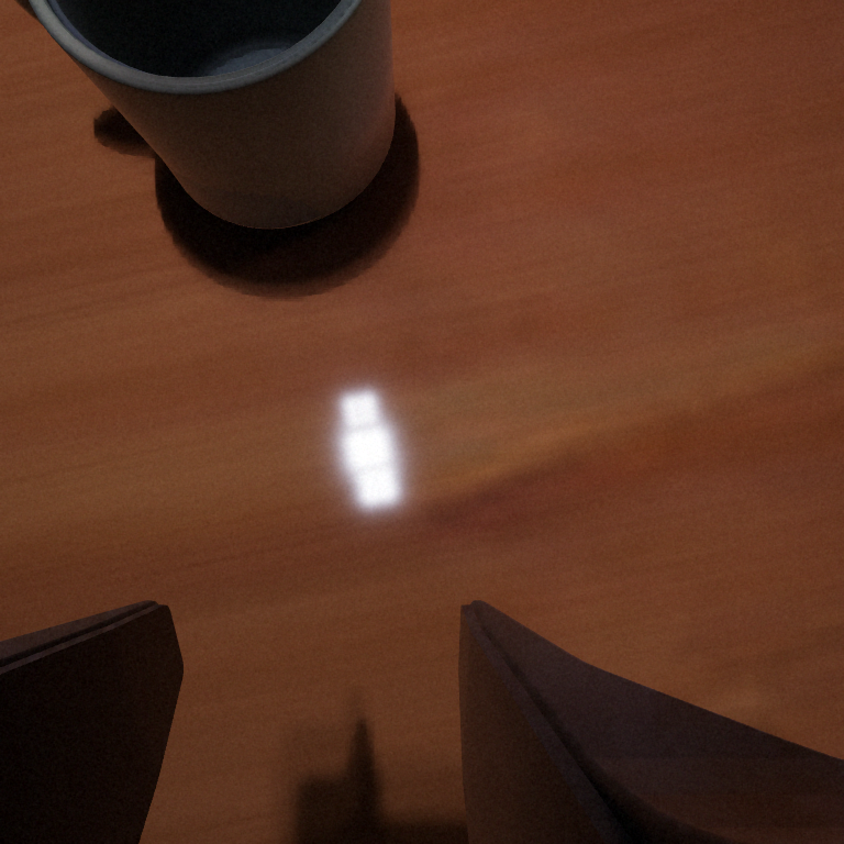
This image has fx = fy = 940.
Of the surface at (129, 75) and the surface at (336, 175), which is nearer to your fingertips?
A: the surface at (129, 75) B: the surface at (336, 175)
A: the surface at (129, 75)

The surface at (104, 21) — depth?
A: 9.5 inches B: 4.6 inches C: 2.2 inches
A: 9.5 inches

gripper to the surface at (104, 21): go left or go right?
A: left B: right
A: left

